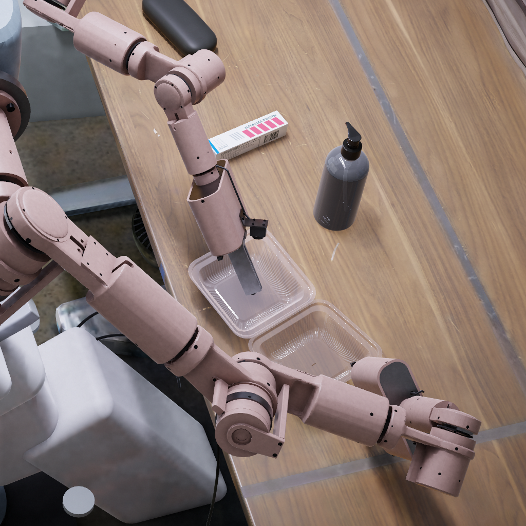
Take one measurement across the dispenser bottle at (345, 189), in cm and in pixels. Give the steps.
Real size ~ 6.9 cm
Edges: (319, 183), (362, 194)
Size in the image = sqrt((362 - 319)**2 + (194 - 183)**2) = 44 px
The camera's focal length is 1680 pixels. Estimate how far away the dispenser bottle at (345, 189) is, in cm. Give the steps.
Distance = focal length * real size / size in the image = 1680 * 6.9 / 44 = 263.5 cm
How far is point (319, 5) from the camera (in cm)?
300.5
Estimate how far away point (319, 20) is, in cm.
298.3
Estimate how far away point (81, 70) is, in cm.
380.3
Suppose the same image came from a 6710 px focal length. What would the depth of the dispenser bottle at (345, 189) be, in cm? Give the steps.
Distance = focal length * real size / size in the image = 6710 * 6.9 / 44 = 1052.2 cm
